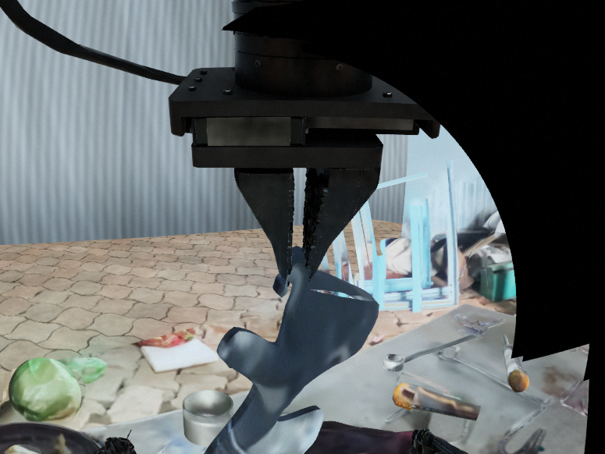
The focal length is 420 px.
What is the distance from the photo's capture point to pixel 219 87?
5.92 inches

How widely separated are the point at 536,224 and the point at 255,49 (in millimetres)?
139

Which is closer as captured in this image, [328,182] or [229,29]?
[229,29]

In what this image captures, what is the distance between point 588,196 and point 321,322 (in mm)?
200

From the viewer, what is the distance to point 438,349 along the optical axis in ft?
1.904

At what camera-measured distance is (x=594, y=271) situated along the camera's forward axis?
0.54 inches

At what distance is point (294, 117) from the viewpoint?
0.464 feet

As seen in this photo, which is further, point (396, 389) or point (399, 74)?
point (396, 389)

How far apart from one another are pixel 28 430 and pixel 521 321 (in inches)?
16.28

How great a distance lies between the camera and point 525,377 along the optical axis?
437 mm

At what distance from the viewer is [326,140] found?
15.2cm

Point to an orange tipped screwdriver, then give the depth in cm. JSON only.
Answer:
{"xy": [408, 399], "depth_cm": 42.2}

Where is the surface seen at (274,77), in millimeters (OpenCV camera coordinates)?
(-9, -52, 138)

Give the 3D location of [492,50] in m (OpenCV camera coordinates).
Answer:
(0.008, -0.007, 0.015)

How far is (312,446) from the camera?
0.327 metres

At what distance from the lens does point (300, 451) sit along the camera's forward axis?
23.5cm

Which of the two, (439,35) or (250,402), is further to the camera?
(250,402)
